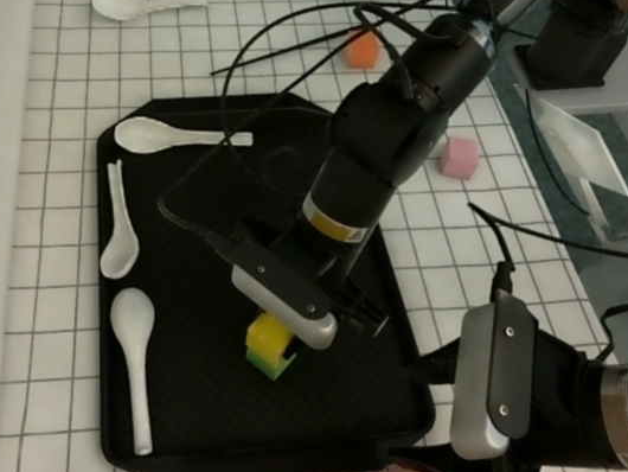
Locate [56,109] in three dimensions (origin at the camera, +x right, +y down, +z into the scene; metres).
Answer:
(-0.311, -0.151, 0.784)

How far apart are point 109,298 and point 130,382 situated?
91mm

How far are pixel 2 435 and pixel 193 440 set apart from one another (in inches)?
6.58

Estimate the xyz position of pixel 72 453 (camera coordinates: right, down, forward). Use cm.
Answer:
(-21.1, 18.8, 59.7)

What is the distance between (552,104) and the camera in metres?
0.89

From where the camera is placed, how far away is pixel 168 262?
2.304ft

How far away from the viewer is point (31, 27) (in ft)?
2.74

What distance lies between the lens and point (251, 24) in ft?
2.99

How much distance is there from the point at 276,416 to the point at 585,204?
0.52 metres

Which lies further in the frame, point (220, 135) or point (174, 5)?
point (174, 5)

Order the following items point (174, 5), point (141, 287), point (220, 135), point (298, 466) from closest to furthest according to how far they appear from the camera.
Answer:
1. point (298, 466)
2. point (141, 287)
3. point (220, 135)
4. point (174, 5)

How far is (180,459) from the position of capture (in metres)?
0.58

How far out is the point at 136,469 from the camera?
0.58 metres

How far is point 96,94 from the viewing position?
80.7cm

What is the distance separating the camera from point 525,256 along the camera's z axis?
2.567 feet

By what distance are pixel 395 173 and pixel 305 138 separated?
0.35 metres

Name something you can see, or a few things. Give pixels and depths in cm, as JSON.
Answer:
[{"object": "white spoon", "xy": [135, 303], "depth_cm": 64.7}, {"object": "pink cube", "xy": [466, 163], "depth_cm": 79.9}]

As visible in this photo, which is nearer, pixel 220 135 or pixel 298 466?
pixel 298 466
